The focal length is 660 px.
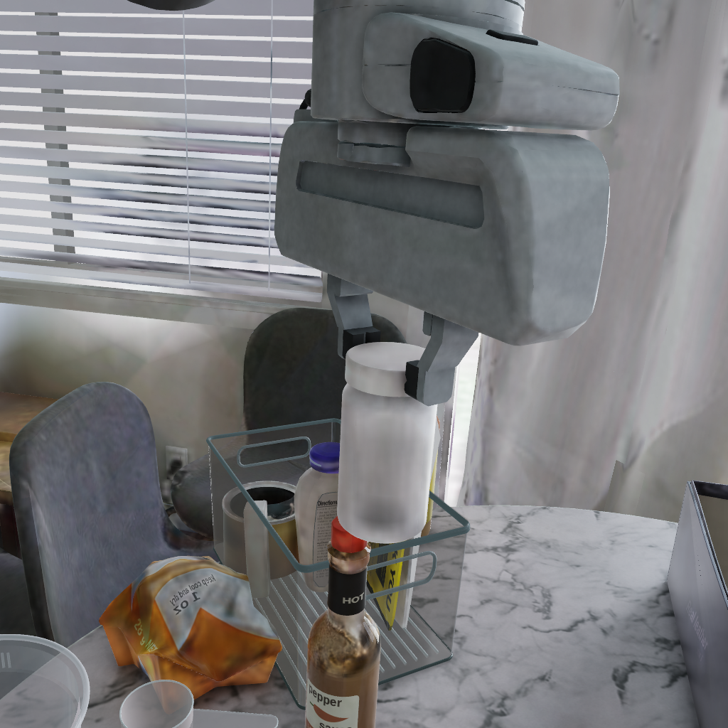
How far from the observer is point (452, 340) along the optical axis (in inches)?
11.23

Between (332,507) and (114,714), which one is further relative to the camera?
(332,507)

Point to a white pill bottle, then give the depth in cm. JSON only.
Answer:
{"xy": [367, 498], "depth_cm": 33.4}

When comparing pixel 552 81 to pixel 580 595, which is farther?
pixel 580 595

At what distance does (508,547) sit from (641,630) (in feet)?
0.526

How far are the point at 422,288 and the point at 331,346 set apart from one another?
134.0 cm

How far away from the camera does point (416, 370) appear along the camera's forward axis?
0.303 m

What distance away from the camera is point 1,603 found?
100.0cm

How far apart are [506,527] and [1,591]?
79.1 centimetres

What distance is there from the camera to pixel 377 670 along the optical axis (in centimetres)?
44.0

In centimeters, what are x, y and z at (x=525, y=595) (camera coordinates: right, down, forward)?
(15.8, 22.5, 64.7)

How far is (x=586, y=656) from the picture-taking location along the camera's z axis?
1.867ft

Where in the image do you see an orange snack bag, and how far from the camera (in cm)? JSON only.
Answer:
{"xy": [195, 640], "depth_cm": 50.0}

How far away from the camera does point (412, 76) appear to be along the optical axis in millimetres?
237

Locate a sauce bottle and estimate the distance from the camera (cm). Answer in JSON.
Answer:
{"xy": [343, 637], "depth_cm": 42.5}

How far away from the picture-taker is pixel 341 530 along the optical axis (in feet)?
1.344

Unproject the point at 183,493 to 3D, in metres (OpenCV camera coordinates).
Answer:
(-0.363, 0.260, 1.331)

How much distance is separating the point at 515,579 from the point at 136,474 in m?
0.685

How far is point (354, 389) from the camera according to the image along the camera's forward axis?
0.327 metres

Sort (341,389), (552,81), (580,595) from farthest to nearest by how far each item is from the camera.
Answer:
1. (341,389)
2. (580,595)
3. (552,81)
